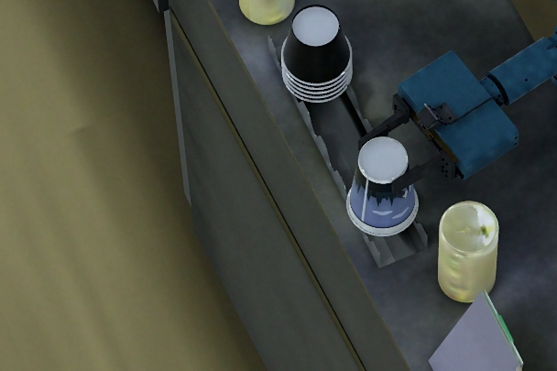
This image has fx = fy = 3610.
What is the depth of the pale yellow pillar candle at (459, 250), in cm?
440.5
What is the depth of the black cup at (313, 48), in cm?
475.2
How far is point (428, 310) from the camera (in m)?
4.549
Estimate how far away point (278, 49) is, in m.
4.699
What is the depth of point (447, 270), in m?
4.490
